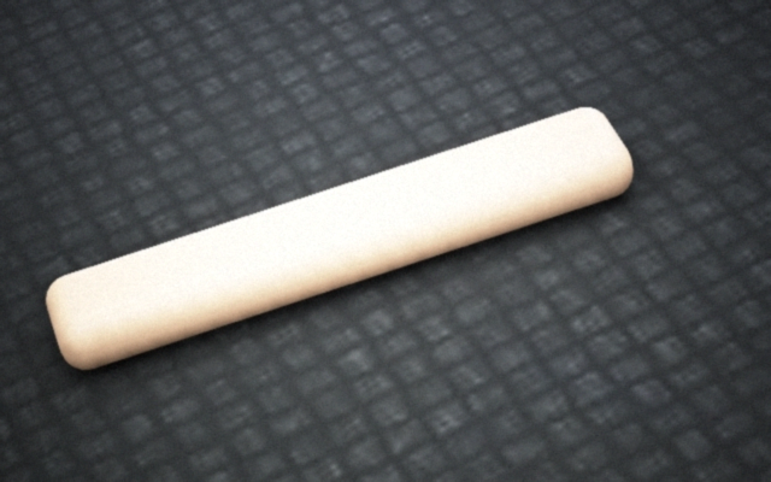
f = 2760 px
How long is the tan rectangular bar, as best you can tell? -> Roughly 11.3 centimeters.
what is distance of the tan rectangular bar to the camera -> The tan rectangular bar sits about 52.4 centimeters away.
